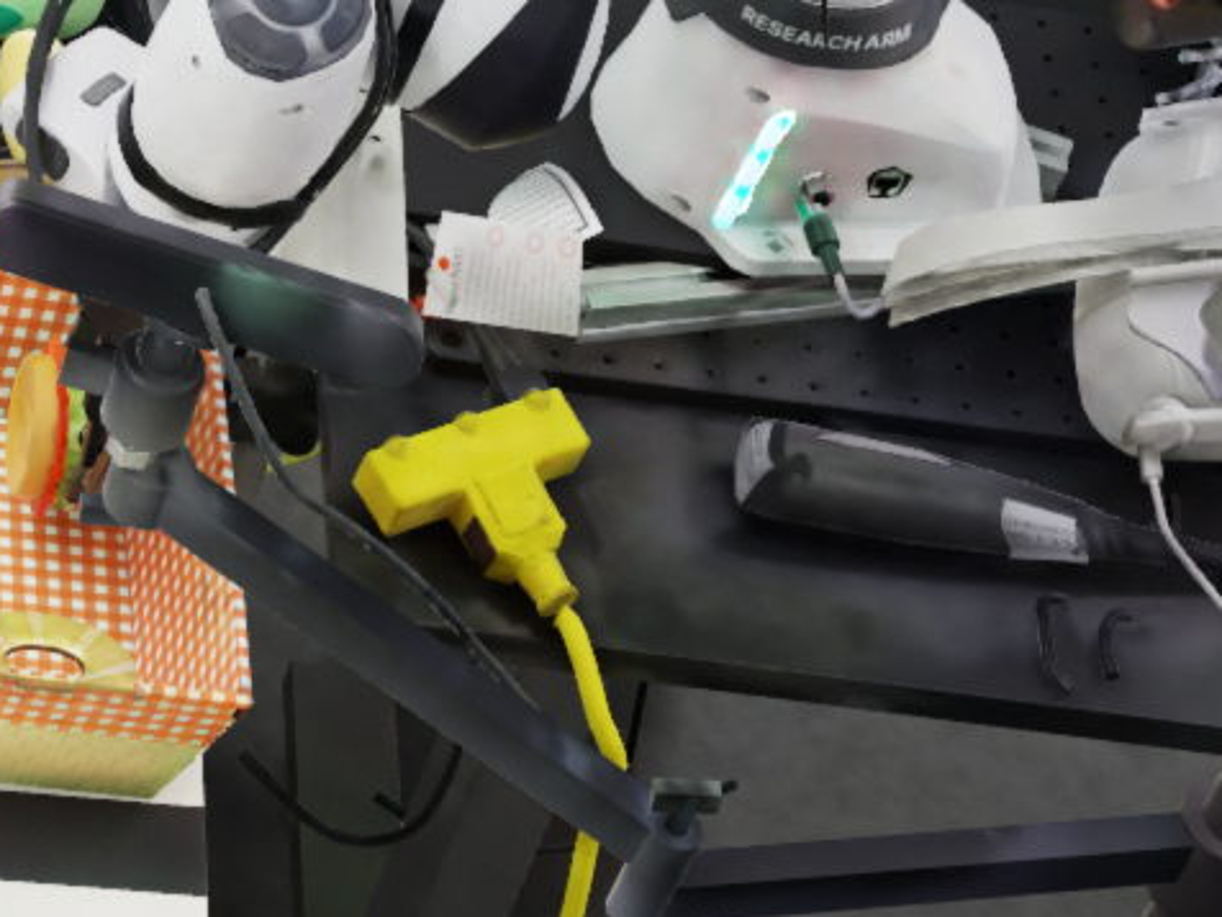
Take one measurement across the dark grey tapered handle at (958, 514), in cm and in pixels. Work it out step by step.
Physical size ~ 4.0 cm
Opposite edges: (952, 549), (969, 465)
Size in the image = sqrt((969 - 952)**2 + (549 - 465)**2) = 86 px
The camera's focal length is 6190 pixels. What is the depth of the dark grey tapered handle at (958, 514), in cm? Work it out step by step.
Depth = focal length * physical size / size in the image = 6190 * 4.0 / 86 = 287.9 cm
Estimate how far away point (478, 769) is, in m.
3.264
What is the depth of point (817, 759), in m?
3.901
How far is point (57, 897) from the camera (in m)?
2.644
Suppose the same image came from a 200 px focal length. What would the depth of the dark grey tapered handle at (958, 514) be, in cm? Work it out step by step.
Depth = focal length * physical size / size in the image = 200 * 4.0 / 86 = 9.3 cm
